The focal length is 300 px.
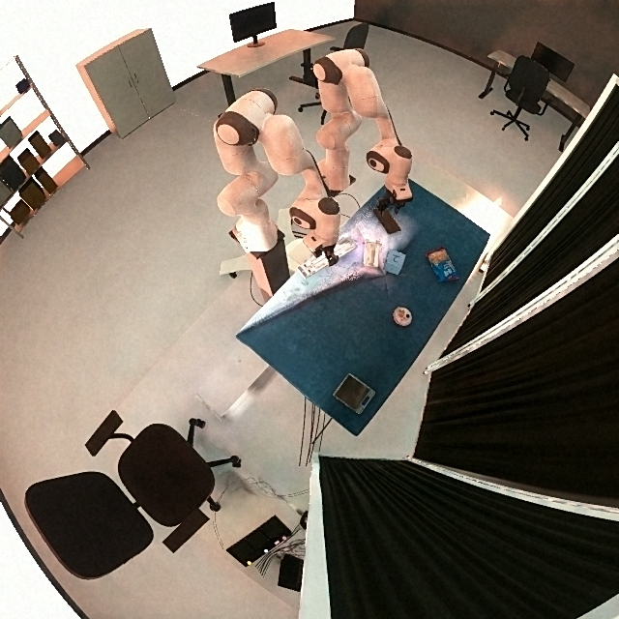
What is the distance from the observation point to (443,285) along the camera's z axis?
1.24 metres

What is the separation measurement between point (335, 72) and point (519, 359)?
3.718ft

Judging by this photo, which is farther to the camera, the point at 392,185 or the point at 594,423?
the point at 392,185

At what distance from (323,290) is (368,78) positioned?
32.73 inches

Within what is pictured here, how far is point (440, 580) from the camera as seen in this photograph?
0.23m

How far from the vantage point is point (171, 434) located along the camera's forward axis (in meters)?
1.29

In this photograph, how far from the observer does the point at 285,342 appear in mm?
1162

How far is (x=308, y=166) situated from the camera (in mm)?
845

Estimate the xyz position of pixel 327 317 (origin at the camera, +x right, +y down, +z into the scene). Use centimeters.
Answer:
(7.1, 3.3, 119.6)

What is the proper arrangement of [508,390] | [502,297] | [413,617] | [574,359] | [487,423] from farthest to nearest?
[502,297]
[487,423]
[508,390]
[574,359]
[413,617]

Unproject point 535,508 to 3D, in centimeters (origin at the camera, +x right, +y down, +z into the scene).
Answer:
(50.6, 44.5, 43.9)

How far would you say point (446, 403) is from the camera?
135.2cm

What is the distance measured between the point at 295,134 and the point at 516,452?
1097mm

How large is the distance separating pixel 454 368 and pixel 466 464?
0.56 meters

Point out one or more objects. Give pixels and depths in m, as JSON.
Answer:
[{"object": "phone holder", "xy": [373, 255], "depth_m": 1.252}, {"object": "snack bag", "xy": [441, 262], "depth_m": 1.238}, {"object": "digital scale", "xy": [353, 389], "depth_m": 1.074}, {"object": "office chair", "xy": [100, 521], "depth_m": 0.828}]

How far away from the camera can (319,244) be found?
40.87 inches

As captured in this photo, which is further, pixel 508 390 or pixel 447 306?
pixel 447 306

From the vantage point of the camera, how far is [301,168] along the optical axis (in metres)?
0.81
